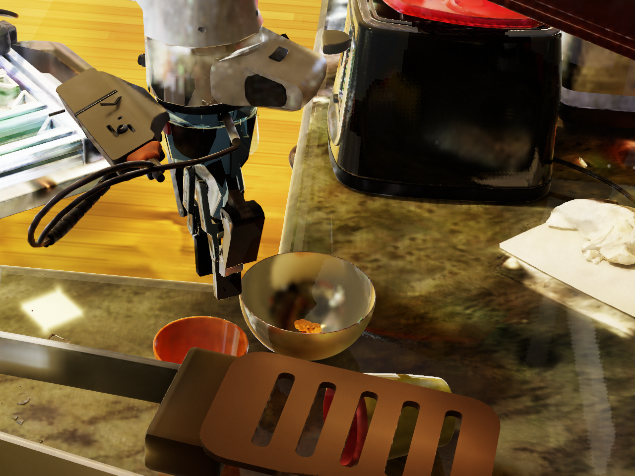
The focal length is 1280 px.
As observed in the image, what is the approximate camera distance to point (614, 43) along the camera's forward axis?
508 millimetres

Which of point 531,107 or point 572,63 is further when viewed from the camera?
point 572,63

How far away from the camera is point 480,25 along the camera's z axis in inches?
50.02

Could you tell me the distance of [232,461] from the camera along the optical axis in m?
0.470

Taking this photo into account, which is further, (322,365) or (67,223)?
(67,223)

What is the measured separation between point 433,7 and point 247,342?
0.467 meters

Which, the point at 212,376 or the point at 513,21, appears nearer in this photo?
the point at 212,376

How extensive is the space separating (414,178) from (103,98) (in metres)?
0.500

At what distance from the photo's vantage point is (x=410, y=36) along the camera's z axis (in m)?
1.287

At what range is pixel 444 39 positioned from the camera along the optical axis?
1.286 metres

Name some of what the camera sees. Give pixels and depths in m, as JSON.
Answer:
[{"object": "bowl", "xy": [267, 312], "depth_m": 1.164}, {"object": "flat rectangular sheet", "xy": [606, 278], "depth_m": 1.268}, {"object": "crumpled tissue", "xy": [616, 230], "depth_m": 1.295}]

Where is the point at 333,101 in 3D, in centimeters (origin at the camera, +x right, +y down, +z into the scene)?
(1.8, -15.3, 142.7)

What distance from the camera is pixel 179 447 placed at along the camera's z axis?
1.570ft

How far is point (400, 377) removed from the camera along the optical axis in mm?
1025

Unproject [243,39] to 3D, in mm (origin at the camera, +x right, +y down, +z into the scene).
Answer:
(-52, -141, 904)

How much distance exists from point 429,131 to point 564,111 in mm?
246

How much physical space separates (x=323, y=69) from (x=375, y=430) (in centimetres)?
49.0

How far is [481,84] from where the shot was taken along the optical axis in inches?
51.40
